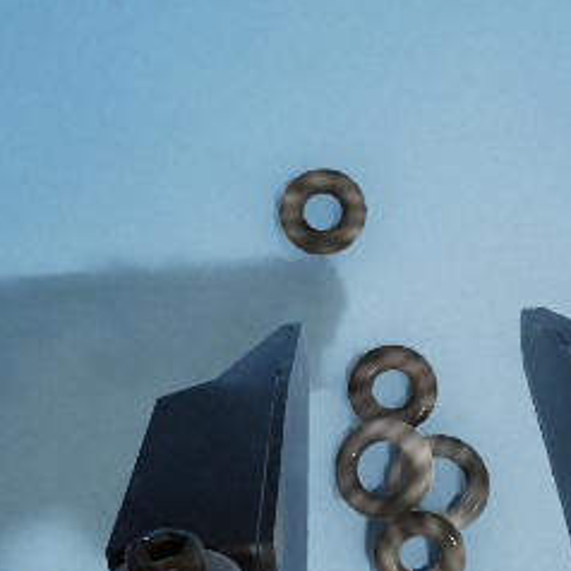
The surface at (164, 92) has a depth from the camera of 0.189m.
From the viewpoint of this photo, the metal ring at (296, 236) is 0.180m away.
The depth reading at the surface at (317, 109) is 0.187m.
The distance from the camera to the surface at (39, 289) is 0.184m.
